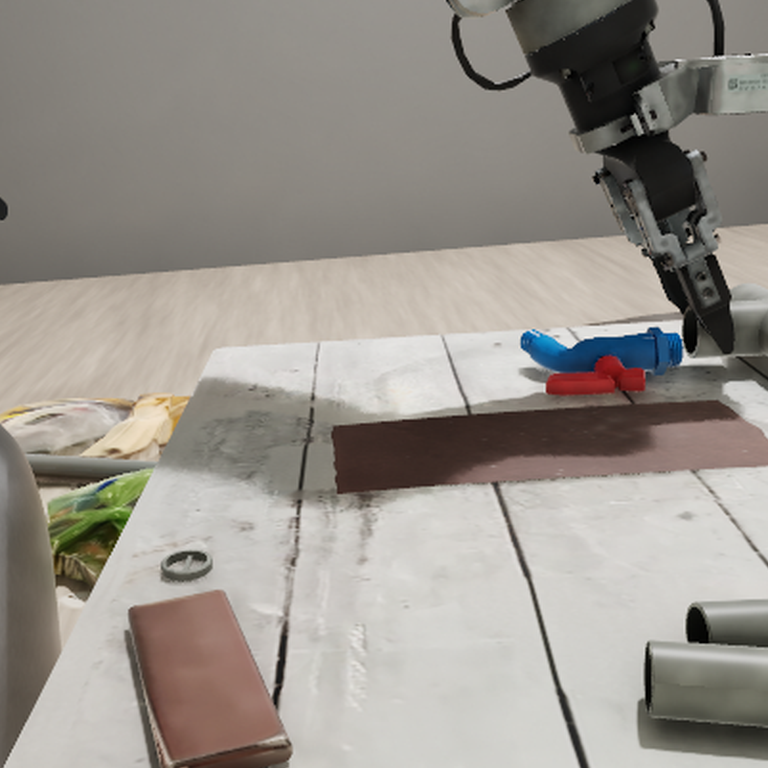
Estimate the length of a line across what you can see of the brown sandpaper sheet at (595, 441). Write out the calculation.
Actual size ≈ 21.1 cm
Edge pixels: (335, 458), (764, 431)
Apparent size = √((764 − 335)² + (458 − 431)²) = 430 px
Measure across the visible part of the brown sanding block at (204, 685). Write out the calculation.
Actual size ≈ 3.6 cm
Edge pixels: (145, 698), (260, 673)
Apparent size = √((260 − 145)² + (698 − 673)²) = 118 px
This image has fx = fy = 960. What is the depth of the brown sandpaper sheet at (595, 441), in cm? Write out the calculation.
Distance from the camera = focal length × actual size ÷ apparent size = 960 × 21.1 ÷ 430 = 47.1 cm
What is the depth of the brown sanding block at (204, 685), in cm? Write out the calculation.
Distance from the camera = focal length × actual size ÷ apparent size = 960 × 3.6 ÷ 118 = 29.3 cm
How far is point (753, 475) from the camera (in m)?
0.427
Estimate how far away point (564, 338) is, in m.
0.667
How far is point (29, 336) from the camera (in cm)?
200.8
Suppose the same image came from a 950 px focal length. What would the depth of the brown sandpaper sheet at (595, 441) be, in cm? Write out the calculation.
Distance from the camera = focal length × actual size ÷ apparent size = 950 × 21.1 ÷ 430 = 46.6 cm
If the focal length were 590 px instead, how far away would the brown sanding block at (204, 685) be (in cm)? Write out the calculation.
Distance from the camera = focal length × actual size ÷ apparent size = 590 × 3.6 ÷ 118 = 18.0 cm
